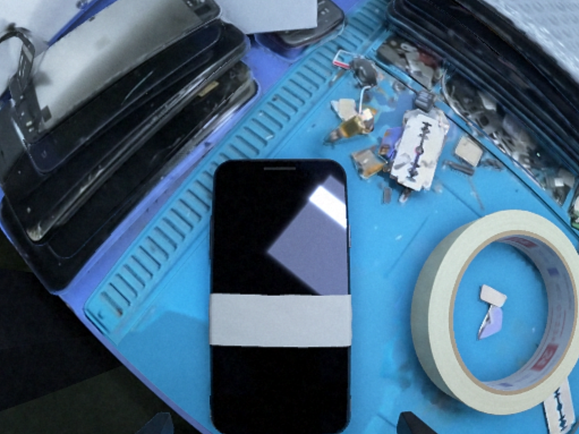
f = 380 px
What's the spatial distance between the cream masking tape roll at [431, 326] and the smartphone at [272, 246]?
8.3 cm
Which of the smartphone at [272, 246] and the cream masking tape roll at [431, 326] is the camera farther from?
the smartphone
What is the depth value of the point at [101, 103]?
18.5 cm
Could you estimate how far the point at [410, 399] is from the camera?
17.5 cm
From the point at [218, 34], how far is the point at [47, 2]?
11.6 cm
How far off is the point at [534, 1] from the point at [493, 299]?
16.1 cm
How far does the camera sit from the point at [493, 299]?
18.1 cm
Could you figure out which of the point at [534, 1] and the point at [47, 2] is farther away?
the point at [47, 2]
